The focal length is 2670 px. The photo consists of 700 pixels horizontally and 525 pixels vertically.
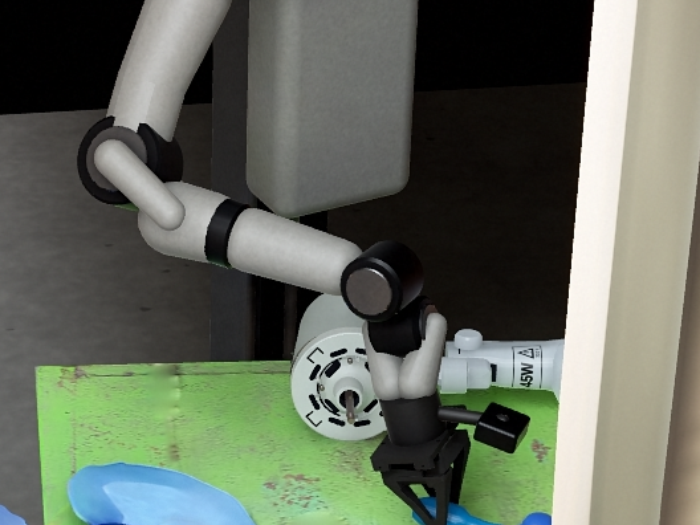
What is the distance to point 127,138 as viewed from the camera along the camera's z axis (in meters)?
2.555

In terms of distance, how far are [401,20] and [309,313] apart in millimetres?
324

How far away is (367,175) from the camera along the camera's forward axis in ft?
9.464

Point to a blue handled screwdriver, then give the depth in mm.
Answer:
[472,524], 2560 mm

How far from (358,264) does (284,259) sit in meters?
0.076

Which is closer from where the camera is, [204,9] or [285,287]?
[204,9]

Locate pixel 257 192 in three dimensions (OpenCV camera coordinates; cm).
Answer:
(-10.0, -7.5, 288.5)

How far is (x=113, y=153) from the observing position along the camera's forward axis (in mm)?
2533

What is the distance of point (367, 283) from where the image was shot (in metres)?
2.467

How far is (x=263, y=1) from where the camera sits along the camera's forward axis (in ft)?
9.093

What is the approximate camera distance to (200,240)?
99.49 inches

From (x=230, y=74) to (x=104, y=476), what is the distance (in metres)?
0.548

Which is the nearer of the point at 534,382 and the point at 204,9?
the point at 204,9

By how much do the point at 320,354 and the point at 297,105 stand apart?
27.0 centimetres

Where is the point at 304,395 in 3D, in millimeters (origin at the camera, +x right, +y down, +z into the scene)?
(-47, 137, 2737)

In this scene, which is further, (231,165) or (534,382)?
(231,165)

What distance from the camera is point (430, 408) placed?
251.1cm

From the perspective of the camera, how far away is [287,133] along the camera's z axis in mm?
2810
